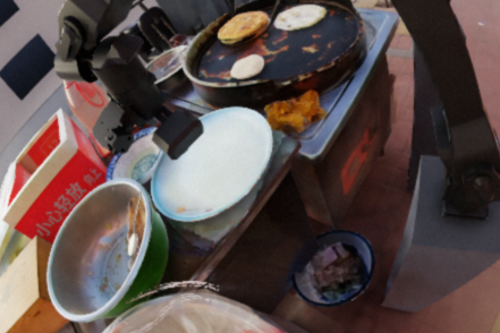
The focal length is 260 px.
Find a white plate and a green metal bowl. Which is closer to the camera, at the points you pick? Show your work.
White plate: at (175, 187), depth: about 50.7 cm
Green metal bowl: at (86, 270), depth: about 43.6 cm
Depths: 43.6 < 50.7
Closer to the camera: green metal bowl
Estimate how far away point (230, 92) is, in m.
0.591
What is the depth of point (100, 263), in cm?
45.7
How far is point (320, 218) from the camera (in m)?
0.861
